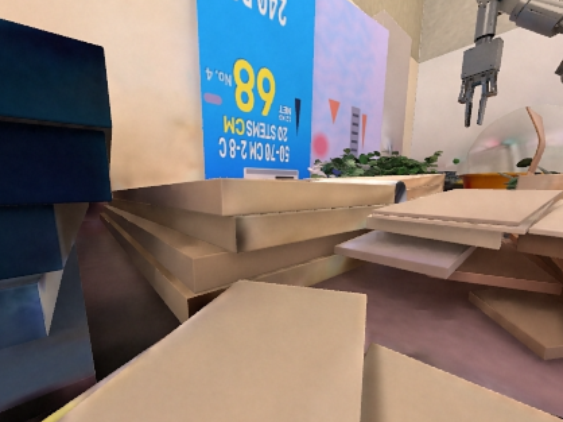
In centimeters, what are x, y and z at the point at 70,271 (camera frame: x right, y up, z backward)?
(-19.1, -5.6, -19.0)

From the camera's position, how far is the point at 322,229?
0.18m

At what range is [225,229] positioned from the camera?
139mm

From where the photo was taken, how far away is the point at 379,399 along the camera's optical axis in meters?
0.07

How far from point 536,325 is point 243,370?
163mm

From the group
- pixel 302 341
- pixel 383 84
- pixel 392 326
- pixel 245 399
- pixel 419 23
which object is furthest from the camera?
pixel 419 23

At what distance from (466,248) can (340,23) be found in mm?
1248

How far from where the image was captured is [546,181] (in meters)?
0.40

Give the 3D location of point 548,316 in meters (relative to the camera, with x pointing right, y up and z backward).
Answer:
(0.155, -0.062, -0.139)

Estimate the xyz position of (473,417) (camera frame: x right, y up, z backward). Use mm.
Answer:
(57, -62, -68)

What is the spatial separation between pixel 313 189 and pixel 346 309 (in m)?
0.09

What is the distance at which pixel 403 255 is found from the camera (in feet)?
0.52

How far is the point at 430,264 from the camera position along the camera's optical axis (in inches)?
5.53

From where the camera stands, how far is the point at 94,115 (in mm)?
110

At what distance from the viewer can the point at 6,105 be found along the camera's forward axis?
3.60 inches

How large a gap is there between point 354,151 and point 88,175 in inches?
48.77

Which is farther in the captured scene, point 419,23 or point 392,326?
point 419,23

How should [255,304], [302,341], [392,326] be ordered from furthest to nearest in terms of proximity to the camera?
1. [392,326]
2. [255,304]
3. [302,341]

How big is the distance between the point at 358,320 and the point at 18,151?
177 mm

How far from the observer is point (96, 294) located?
0.555ft

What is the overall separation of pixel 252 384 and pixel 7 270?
0.14 meters

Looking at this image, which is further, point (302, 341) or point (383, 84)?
point (383, 84)
